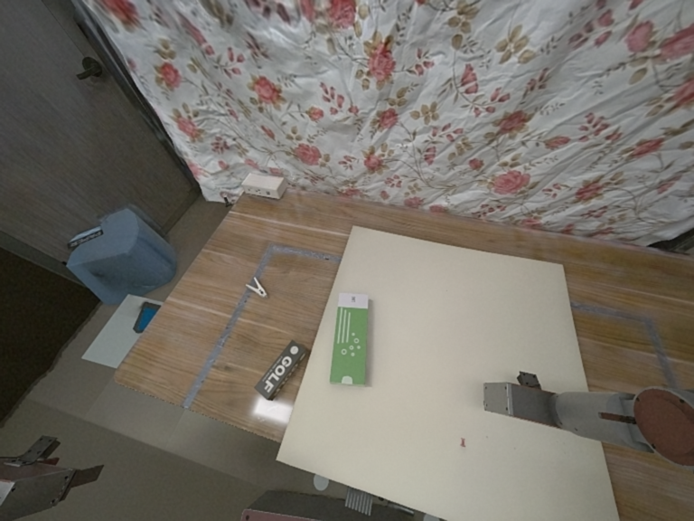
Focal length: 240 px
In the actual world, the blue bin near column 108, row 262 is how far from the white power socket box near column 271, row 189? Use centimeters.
About 126.4 cm.
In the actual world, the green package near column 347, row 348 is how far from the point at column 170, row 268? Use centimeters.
About 169.9 cm.
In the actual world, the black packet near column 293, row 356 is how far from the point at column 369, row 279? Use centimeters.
About 28.2 cm.
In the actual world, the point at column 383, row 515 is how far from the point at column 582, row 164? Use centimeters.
About 135.3 cm.
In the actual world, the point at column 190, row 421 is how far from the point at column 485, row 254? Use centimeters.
About 160.2 cm.
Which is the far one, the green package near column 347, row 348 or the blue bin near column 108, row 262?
The blue bin.
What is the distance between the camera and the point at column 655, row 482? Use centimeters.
About 45.6 cm.
